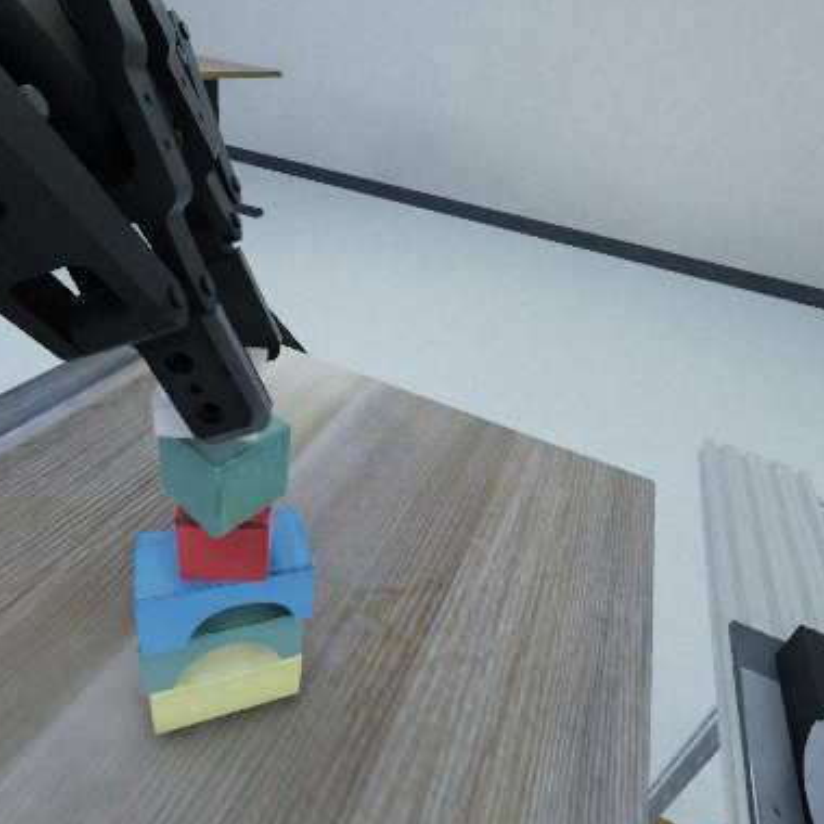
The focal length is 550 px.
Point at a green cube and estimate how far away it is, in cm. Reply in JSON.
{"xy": [213, 491], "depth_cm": 15.7}
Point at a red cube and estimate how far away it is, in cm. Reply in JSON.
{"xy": [200, 560], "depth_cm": 18.2}
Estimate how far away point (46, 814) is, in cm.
20.1
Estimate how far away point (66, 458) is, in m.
0.35
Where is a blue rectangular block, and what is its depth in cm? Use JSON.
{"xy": [291, 575], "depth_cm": 19.8}
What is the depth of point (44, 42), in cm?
9.1
